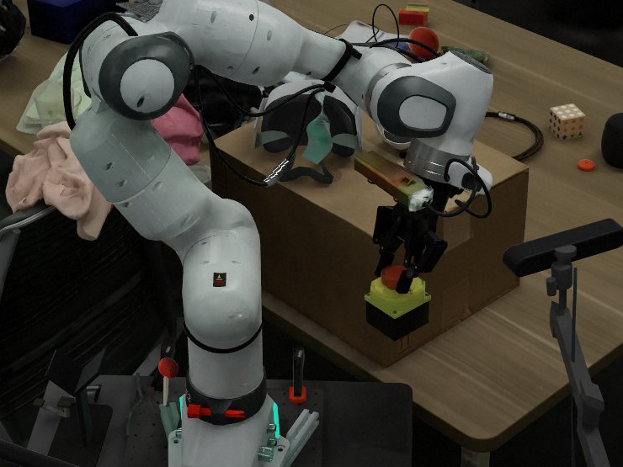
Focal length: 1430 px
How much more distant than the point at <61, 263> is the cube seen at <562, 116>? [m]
~0.51m
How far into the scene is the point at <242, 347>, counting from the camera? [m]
~2.01m
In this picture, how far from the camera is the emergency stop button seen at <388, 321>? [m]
~2.13m
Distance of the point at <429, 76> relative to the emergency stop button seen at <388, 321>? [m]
~0.38m
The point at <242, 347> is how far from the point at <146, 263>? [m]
~0.87m
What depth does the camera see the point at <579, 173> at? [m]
~2.99m
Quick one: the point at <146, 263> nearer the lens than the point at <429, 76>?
no
